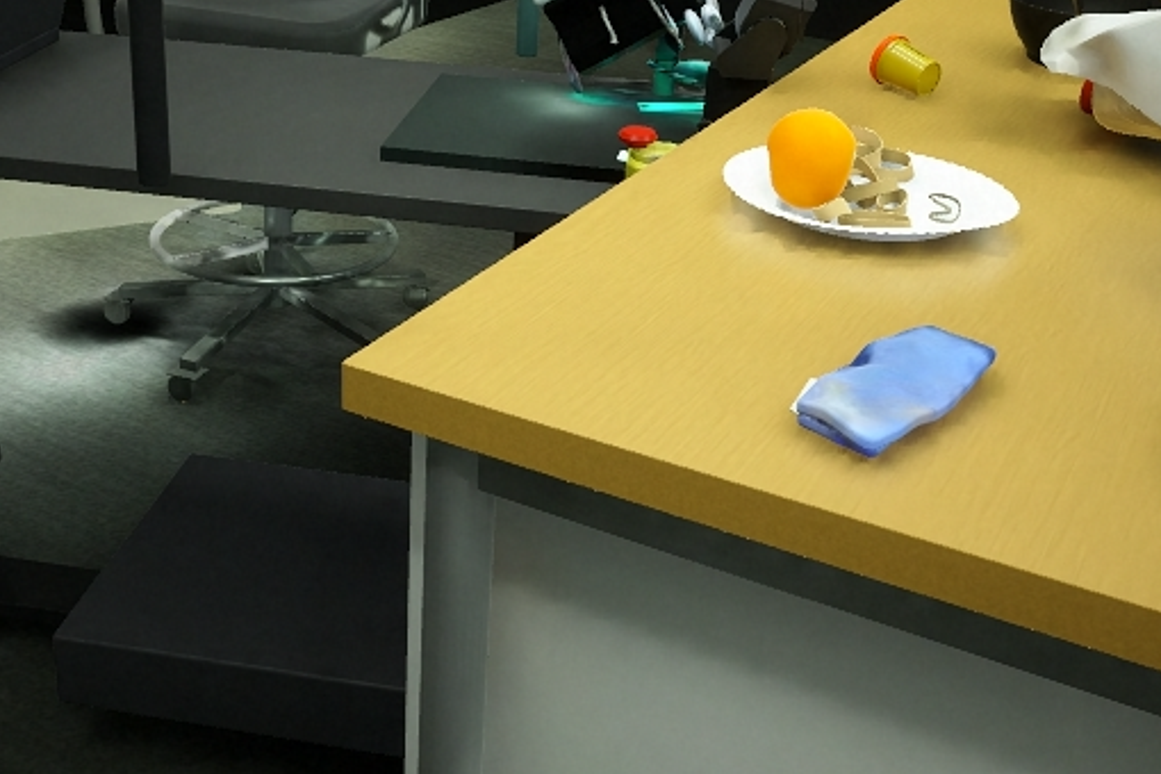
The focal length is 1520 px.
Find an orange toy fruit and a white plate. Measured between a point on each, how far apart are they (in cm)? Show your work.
Orange toy fruit: pixel (820, 151), depth ≈ 113.6 cm
White plate: pixel (745, 178), depth ≈ 120.4 cm
Offset in the image plane ≈ 4.8 cm
Depth offset = 120.4 - 113.6 = 6.8 cm
Straight-line distance = √(offset in the image plane² + depth offset²) = √(4.8² + 6.8²) = 8.3 cm
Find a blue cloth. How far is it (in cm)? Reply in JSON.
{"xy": [902, 392], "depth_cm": 86.6}
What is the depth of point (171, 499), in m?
2.030
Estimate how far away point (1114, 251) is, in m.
1.131
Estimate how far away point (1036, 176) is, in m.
1.287
